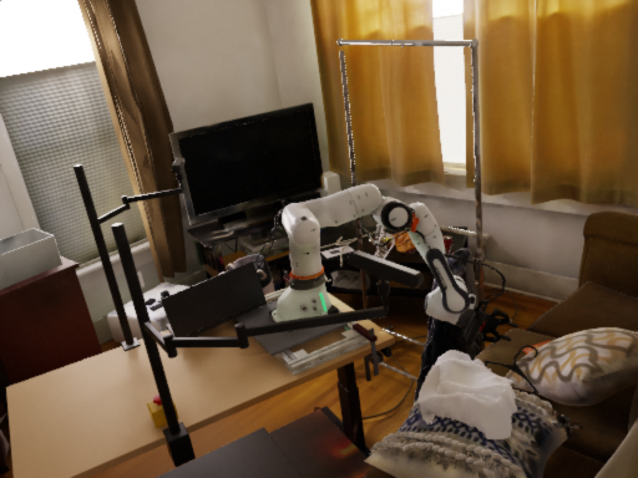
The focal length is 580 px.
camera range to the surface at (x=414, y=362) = 3.06 m
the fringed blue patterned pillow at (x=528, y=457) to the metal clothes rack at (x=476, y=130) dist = 1.18 m
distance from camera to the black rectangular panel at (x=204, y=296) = 2.08 m
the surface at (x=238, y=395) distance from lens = 1.78 m
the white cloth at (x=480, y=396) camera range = 1.69 m
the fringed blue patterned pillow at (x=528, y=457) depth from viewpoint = 1.59 m
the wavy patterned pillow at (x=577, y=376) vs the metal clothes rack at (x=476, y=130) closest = the wavy patterned pillow
